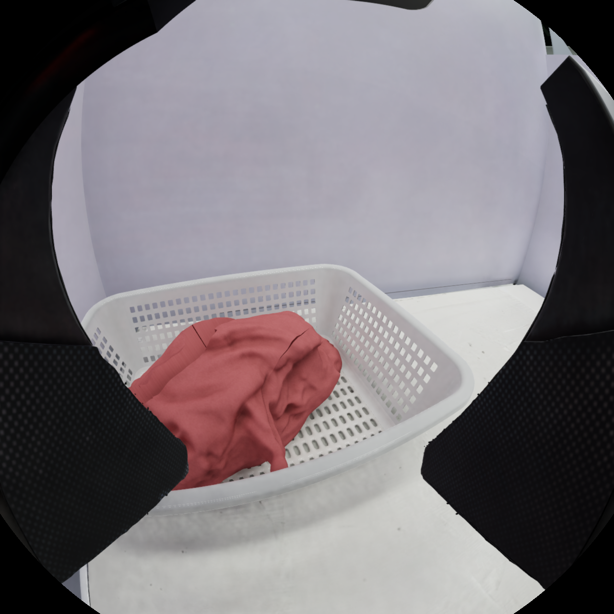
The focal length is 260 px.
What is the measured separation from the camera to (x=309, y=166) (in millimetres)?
356

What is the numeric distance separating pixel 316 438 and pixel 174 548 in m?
0.179

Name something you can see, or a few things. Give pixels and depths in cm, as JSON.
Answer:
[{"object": "white plastic basket", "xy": [434, 397], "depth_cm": 20.2}]

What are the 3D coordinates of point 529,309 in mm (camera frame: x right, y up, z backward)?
(609, -6, -512)

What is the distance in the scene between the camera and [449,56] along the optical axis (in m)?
0.278

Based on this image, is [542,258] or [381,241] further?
[542,258]

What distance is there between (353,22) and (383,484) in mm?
641

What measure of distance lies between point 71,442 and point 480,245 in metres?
0.763

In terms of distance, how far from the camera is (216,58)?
224 mm

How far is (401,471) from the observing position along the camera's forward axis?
0.204 metres

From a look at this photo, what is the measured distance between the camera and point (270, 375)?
19.8 centimetres

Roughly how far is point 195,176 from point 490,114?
654 millimetres

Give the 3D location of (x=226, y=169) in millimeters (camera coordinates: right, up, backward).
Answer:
(-117, 200, -322)

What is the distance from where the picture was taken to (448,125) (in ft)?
1.209

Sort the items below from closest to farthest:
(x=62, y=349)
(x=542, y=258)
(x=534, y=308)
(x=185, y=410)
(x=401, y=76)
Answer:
(x=62, y=349), (x=185, y=410), (x=401, y=76), (x=534, y=308), (x=542, y=258)

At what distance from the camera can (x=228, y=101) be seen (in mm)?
269

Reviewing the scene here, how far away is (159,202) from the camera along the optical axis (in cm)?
31.2

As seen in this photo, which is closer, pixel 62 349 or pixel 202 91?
pixel 62 349
